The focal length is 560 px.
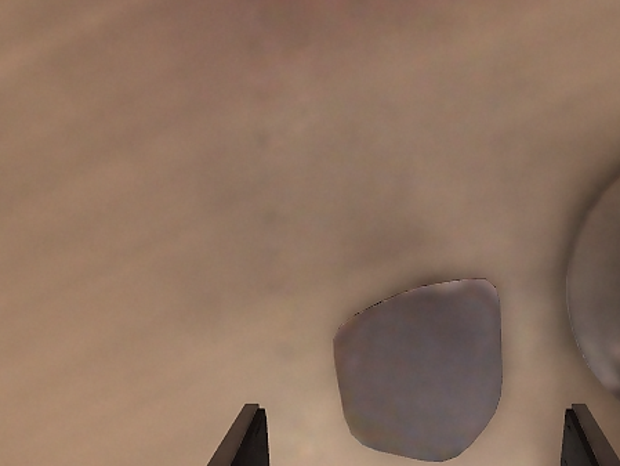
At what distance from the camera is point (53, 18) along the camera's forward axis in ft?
0.809

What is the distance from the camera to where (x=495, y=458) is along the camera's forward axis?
22.2 cm

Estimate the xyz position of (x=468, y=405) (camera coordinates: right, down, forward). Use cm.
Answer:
(6.6, 7.0, 22.0)

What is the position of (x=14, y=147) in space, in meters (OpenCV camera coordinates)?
(-0.114, -0.035, 0.253)

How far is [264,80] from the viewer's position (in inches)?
9.10

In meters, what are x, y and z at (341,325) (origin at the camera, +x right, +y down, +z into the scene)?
(0.015, 0.037, 0.229)

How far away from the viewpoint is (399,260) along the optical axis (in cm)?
22.5

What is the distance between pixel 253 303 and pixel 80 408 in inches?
3.33

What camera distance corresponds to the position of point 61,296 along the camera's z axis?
25.4cm

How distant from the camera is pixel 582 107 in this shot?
20.6 cm

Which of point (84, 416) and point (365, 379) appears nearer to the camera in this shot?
point (365, 379)

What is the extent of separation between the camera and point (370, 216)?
8.90 inches

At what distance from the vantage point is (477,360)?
0.219 m

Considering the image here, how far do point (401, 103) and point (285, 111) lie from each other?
0.047 meters

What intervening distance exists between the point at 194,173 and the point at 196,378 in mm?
84

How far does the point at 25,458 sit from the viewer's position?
0.262m

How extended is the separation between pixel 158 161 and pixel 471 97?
129 mm

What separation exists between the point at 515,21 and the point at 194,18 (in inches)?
5.04

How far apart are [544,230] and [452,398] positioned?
0.078 metres

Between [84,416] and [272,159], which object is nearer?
[272,159]
